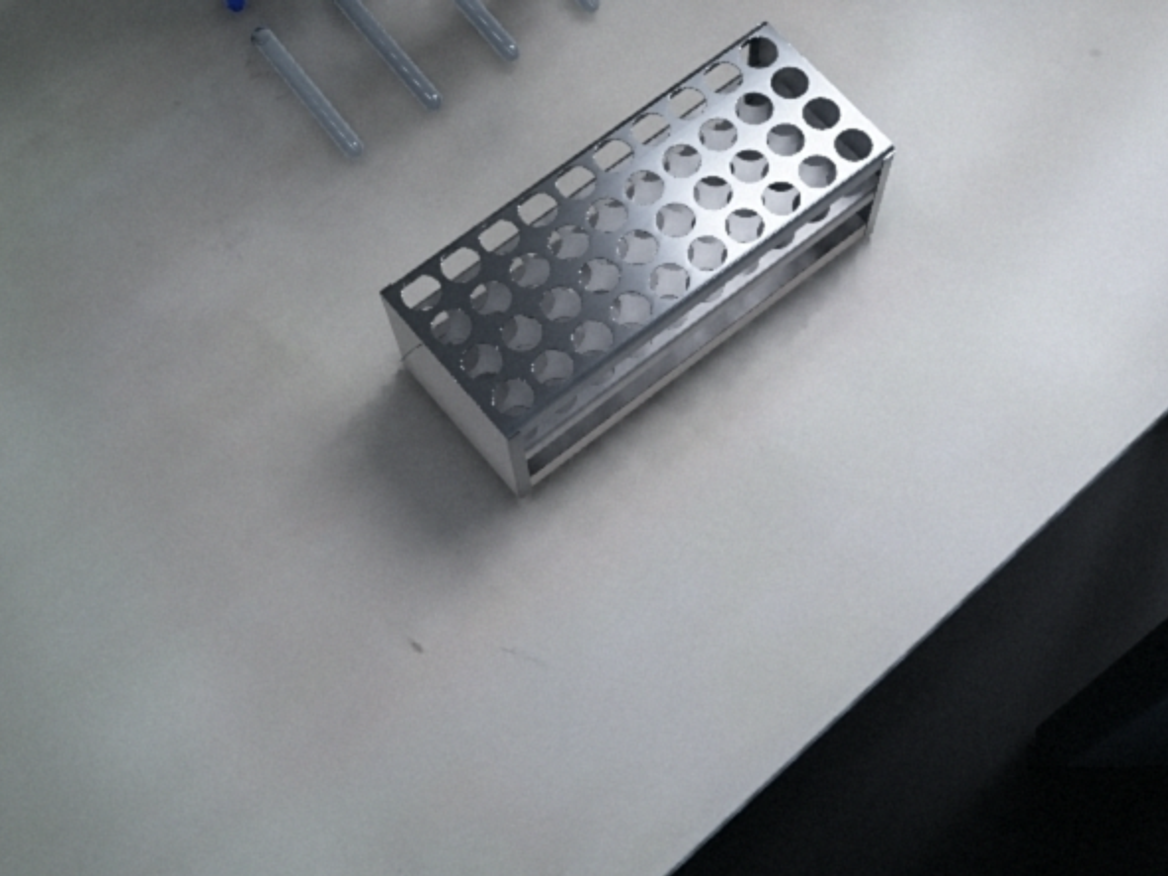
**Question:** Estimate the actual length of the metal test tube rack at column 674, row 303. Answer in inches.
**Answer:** 11.3

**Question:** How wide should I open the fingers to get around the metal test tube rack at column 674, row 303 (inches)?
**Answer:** 5.2

